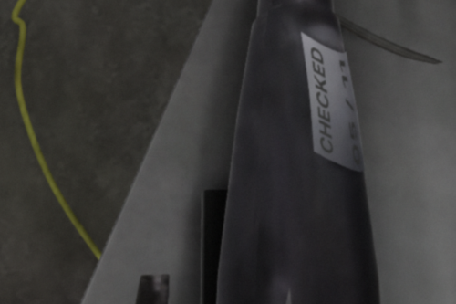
Please give the horizontal and the vertical move that line up the jaws with the point at (272, 136).
A: 0.3 in to the left and 1.4 in down B: 0.3 in to the left and 1.4 in up
B
Please give the horizontal and the vertical move that line up the jaws with the point at (430, 85).
A: 2.1 in to the right and 1.7 in up B: 2.1 in to the right and 1.7 in down C: 2.1 in to the left and 1.7 in down D: 2.1 in to the left and 1.7 in up
A
Within 0.95 in, is the end effector aimed at the point at (116, 275)?
A: Yes B: No
B
